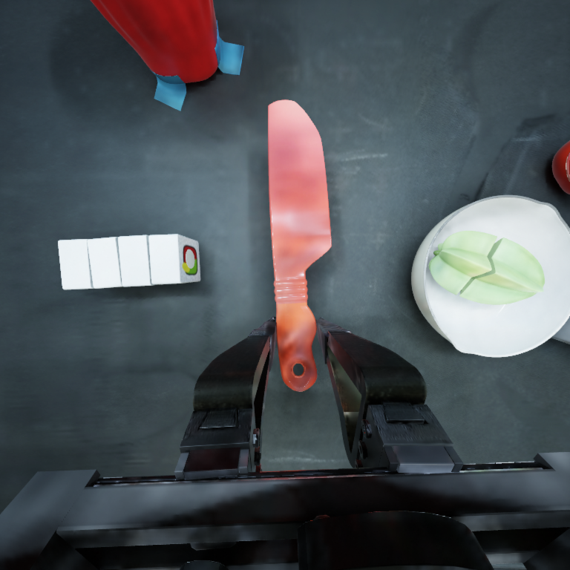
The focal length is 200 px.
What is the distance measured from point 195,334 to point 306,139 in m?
0.183

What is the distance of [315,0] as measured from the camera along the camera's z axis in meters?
0.173

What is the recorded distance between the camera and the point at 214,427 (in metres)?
0.062

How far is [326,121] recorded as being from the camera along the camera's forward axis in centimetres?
17.9

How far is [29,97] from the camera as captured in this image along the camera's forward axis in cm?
18.0

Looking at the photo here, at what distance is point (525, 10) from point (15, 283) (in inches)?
20.20

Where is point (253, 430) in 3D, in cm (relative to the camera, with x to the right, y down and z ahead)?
(-1.1, 4.9, 6.8)

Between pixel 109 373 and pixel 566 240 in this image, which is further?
pixel 109 373

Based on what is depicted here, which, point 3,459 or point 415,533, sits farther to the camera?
point 3,459

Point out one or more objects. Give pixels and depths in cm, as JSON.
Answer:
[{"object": "green toy star fruit", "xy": [464, 265], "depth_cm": 14.7}, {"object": "red toy knife", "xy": [307, 185], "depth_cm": 13.8}, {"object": "white rectangular block", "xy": [182, 263], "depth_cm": 15.4}]

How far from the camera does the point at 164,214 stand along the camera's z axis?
0.185 m

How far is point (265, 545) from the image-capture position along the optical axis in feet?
0.187

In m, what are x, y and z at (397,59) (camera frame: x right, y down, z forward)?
(0.097, -0.196, 0.175)

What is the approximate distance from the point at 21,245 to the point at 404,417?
0.318 meters

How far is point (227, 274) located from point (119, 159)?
14.2 cm

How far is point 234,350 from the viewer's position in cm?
9.5

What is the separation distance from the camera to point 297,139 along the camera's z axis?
13.7 centimetres

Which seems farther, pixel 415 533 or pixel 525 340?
pixel 525 340
